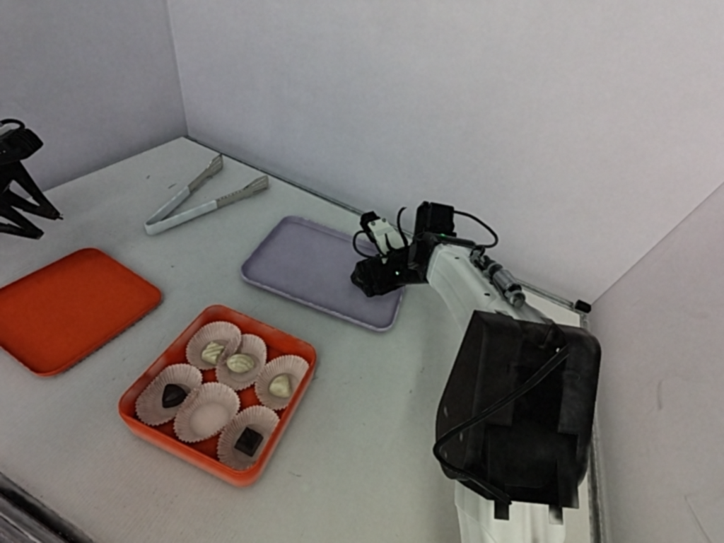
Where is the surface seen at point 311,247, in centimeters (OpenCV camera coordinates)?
(-10.8, -5.2, 73.1)

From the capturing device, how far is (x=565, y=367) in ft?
0.791

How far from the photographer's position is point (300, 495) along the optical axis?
0.419 meters

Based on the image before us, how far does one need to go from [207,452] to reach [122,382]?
6.27 inches

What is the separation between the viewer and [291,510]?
0.406 metres

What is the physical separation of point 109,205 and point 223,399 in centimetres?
50.9

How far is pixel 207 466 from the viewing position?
15.63 inches

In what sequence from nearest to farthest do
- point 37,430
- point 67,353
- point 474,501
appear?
point 474,501 < point 37,430 < point 67,353

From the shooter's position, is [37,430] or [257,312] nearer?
[37,430]

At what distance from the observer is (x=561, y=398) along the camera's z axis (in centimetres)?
24.1

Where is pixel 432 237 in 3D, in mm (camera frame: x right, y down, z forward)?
(90, -44, 438)

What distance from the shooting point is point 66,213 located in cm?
66.1

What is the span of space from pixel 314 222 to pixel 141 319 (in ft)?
1.257

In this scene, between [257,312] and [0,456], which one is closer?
[0,456]

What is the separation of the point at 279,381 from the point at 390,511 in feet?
0.719

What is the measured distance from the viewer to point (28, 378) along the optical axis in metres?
0.449

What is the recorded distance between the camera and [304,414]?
487 millimetres
